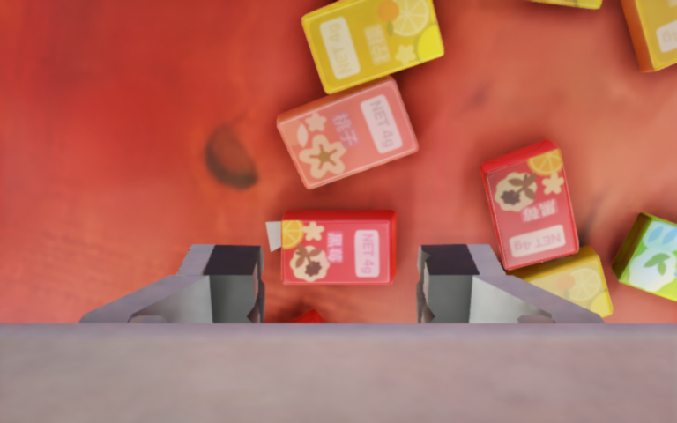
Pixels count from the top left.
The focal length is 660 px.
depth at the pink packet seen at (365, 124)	13.7 cm
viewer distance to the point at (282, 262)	14.9 cm
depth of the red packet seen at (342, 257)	14.8 cm
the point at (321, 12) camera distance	12.9 cm
